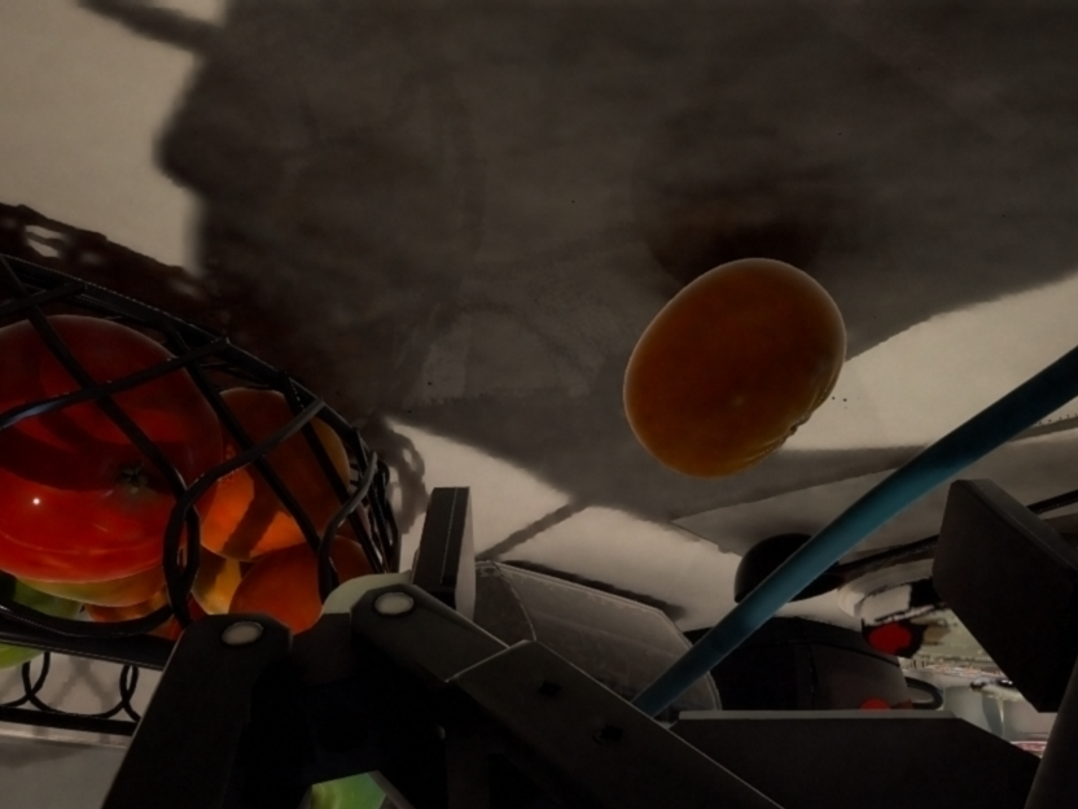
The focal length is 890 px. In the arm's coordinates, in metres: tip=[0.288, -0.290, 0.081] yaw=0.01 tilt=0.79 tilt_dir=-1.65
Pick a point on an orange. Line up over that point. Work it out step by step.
Orange: pixel (752, 344)
Going straight down, the gripper lands at: (694, 197)
Error right in the image ~ 0.013 m
Error up in the image ~ -0.003 m
Image right, in the arm's axes = (cos(yaw), sin(yaw)) = (cos(0.01), sin(0.01)) = (1.000, 0.010)
Image up, in the arm's axes = (-sin(yaw), cos(yaw)) = (-0.010, 1.000)
Move = error right * image right + error up * image up = 0.013 * (1.000, 0.010) + (-0.003) * (-0.010, 1.000) = (0.013, -0.003) m
Goal = tip + move = (0.288, -0.290) + (0.013, -0.003) = (0.301, -0.293) m
Length of the move = sqrt(0.013**2 + (-0.003)**2) = 0.013 m
Lined up before moving (within 0.02 m)? 0.013 < 0.02, so yes
